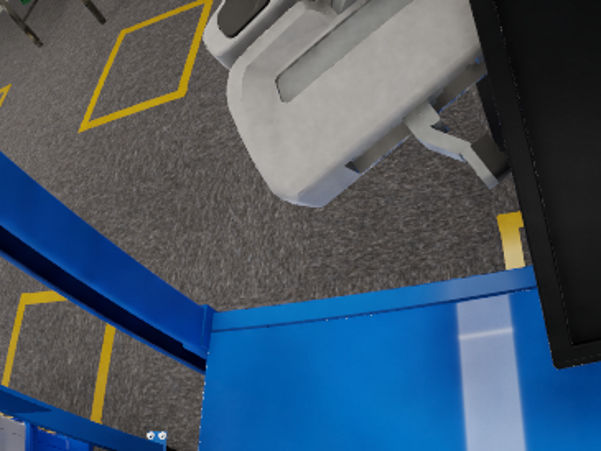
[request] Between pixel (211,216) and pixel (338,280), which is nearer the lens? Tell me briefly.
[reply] Should be pixel (338,280).
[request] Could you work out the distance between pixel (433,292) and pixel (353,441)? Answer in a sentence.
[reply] That's roughly 0.5 feet.
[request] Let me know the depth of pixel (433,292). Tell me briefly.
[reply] Estimated at 1.6 feet.
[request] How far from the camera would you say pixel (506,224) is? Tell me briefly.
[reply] 4.4 feet or so.
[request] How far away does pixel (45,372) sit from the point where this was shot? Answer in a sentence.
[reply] I'd estimate 6.0 feet.
